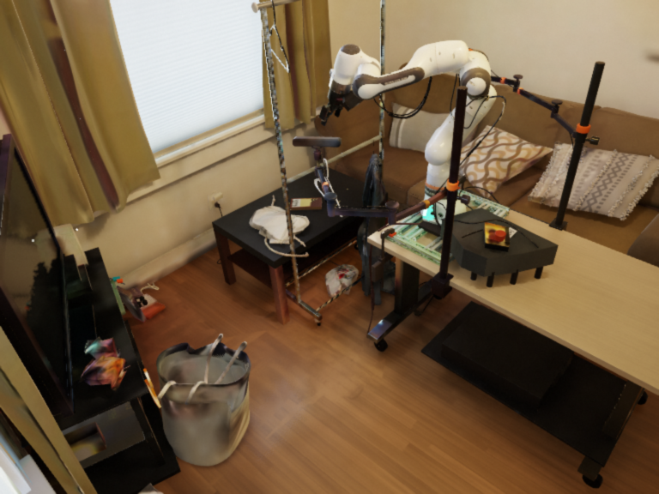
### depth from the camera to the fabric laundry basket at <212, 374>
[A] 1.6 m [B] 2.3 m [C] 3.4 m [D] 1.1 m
[B] 2.3 m

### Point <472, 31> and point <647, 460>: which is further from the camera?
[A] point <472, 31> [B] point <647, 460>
[A] point <472, 31>

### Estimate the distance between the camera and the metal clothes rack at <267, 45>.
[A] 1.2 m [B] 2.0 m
[B] 2.0 m

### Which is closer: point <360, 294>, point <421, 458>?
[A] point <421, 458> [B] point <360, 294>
[A] point <421, 458>

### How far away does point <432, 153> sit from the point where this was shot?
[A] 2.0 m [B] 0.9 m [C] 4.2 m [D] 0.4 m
[A] 2.0 m

